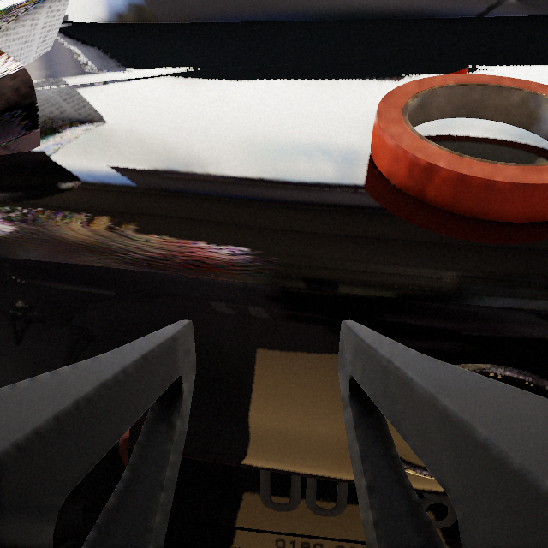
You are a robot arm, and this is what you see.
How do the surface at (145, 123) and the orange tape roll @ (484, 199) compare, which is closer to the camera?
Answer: orange tape roll @ (484, 199)
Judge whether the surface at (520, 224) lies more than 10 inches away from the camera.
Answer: nope
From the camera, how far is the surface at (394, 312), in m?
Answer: 0.145
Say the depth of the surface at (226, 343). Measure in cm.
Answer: 16.7
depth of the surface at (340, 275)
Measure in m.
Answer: 0.147
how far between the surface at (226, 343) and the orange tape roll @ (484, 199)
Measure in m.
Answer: 0.113
